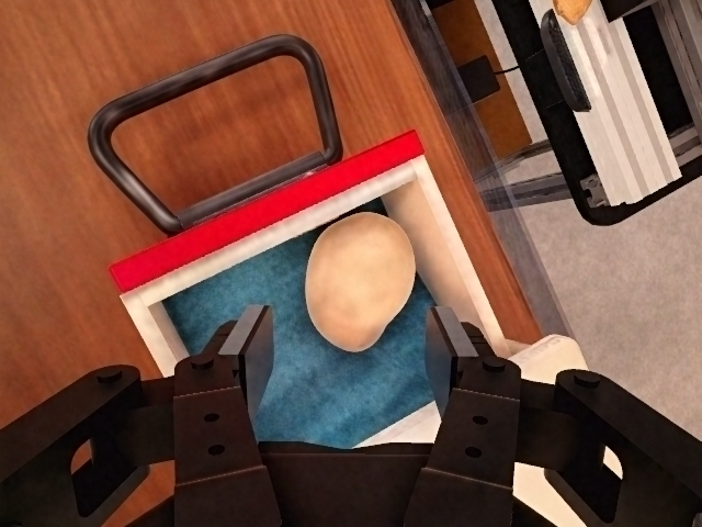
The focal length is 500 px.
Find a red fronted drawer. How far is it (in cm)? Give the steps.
Pixel: (244, 216)
Opposite edges: (125, 307), (433, 177)
Size in the image = √((433 − 125)² + (307 − 177)²) = 334 px
Actual size ≈ 11.1 cm
Depth = focal length × actual size / size in the image = 500 × 11.1 / 334 = 16.6 cm
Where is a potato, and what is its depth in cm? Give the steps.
Pixel: (375, 264)
Opposite edges: (317, 328), (398, 224)
Size in the image = √((398 − 317)² + (328 − 224)²) = 132 px
Actual size ≈ 5.1 cm
Depth = focal length × actual size / size in the image = 500 × 5.1 / 132 = 19.3 cm
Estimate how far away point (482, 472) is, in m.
0.071
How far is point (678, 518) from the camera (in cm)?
7.7
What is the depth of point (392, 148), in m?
0.174
